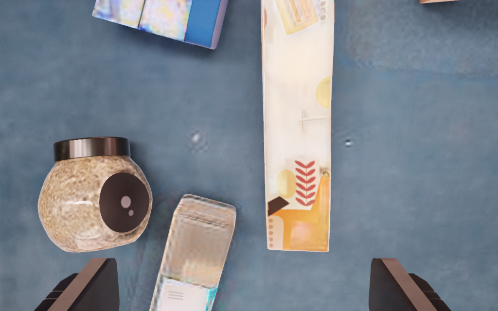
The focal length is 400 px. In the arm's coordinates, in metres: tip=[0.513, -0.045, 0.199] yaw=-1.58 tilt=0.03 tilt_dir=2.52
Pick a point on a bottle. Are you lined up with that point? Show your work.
Bottle: pixel (188, 246)
Spot straight below the gripper: (252, 137)
Error right in the picture ≈ -0.057 m
Error up in the picture ≈ -0.092 m
Picture right, in the arm's axes = (cos(yaw), sin(yaw)) = (cos(-1.58), sin(-1.58)) = (-0.009, -1.000)
Picture up, in the arm's axes = (-sin(yaw), cos(yaw)) = (1.000, -0.009)
Move = error right * picture right + error up * picture up = -0.057 * (-0.009, -1.000) + (-0.092) * (1.000, -0.009) = (-0.091, 0.058) m
Target = tip + move = (0.513, -0.045) + (-0.091, 0.058) = (0.422, 0.013) m
Length of the move = sqrt((-0.091)^2 + 0.058^2) = 0.108 m
Lined up (within 0.02 m)? 0.108 >= 0.02, so no
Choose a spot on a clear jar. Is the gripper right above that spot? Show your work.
Clear jar: pixel (80, 191)
Spot straight below the gripper: (252, 137)
Error right in the picture ≈ -0.136 m
Error up in the picture ≈ -0.027 m
Picture right, in the arm's axes = (cos(yaw), sin(yaw)) = (cos(-1.58), sin(-1.58)) = (-0.009, -1.000)
Picture up, in the arm's axes = (-sin(yaw), cos(yaw)) = (1.000, -0.009)
Move = error right * picture right + error up * picture up = -0.136 * (-0.009, -1.000) + (-0.027) * (1.000, -0.009) = (-0.026, 0.136) m
Target = tip + move = (0.513, -0.045) + (-0.026, 0.136) = (0.487, 0.091) m
Length of the move = sqrt((-0.026)^2 + 0.136^2) = 0.138 m
Lined up (within 0.02 m)? 0.138 >= 0.02, so no
